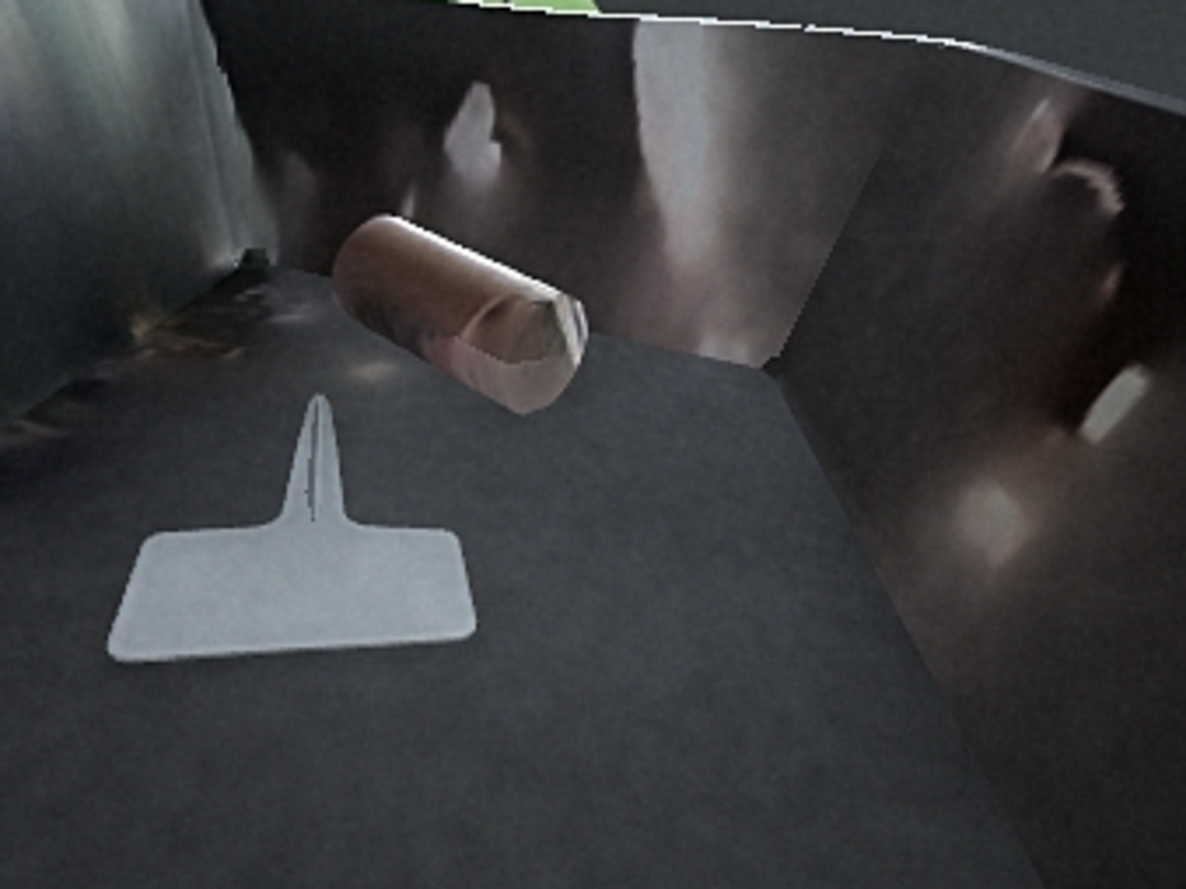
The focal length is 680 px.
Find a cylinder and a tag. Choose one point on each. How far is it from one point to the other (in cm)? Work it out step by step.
Cylinder: at (463, 292), depth ~ 20.3 cm
Tag: at (169, 589), depth ~ 12.6 cm
Gap across the image ~ 8.9 cm
Depth gap = 20.3 - 12.6 = 7.7 cm
Distance = sqrt(gap across the image**2 + depth gap**2) = sqrt(8.9**2 + 7.7**2) = 11.8 cm
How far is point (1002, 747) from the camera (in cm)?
13.3
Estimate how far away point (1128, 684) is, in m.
0.115
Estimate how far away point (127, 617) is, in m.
0.119
